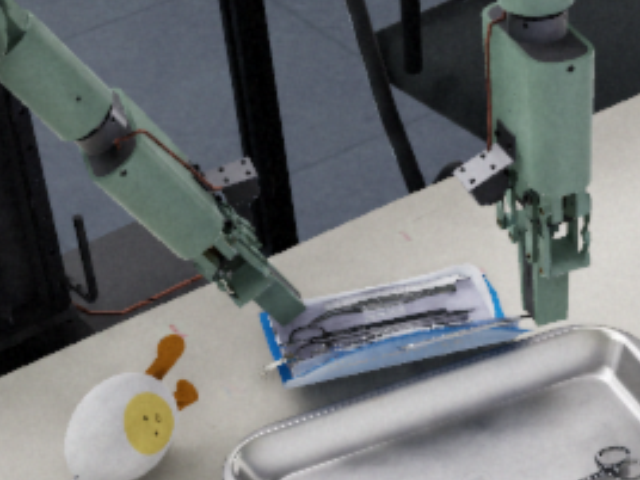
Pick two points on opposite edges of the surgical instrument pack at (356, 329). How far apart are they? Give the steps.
Real size ≈ 16.9 cm
Opposite edges: (270, 349), (498, 299)
Apparent size = √((498 - 270)² + (349 - 299)²) = 233 px
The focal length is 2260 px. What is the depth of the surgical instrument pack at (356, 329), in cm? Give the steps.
Depth = focal length × real size / apparent size = 2260 × 16.9 / 233 = 163.9 cm
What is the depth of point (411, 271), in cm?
169.9
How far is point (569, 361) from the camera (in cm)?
157.7
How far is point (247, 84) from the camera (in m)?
2.695
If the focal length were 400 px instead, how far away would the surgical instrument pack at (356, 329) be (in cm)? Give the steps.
Depth = focal length × real size / apparent size = 400 × 16.9 / 233 = 29.0 cm
